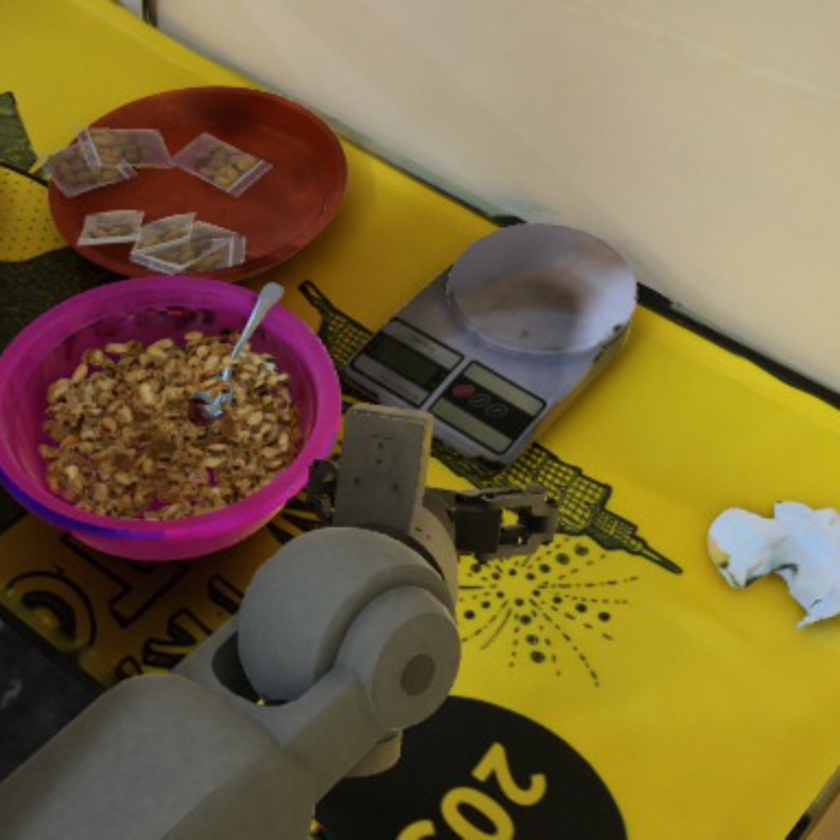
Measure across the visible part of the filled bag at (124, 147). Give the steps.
True size ≈ 7.6 cm
Opposite edges: (78, 146), (166, 148)
Apparent size = √((166 − 78)² + (148 − 146)²) = 88 px
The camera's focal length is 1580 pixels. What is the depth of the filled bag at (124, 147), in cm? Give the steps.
Distance from the camera = focal length × true size / apparent size = 1580 × 7.6 / 88 = 136.5 cm
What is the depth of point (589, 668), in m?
1.047
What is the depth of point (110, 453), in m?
1.138
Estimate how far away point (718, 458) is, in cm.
116.1
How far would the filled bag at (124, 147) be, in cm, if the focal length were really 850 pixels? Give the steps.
Distance from the camera = focal length × true size / apparent size = 850 × 7.6 / 88 = 73.4 cm
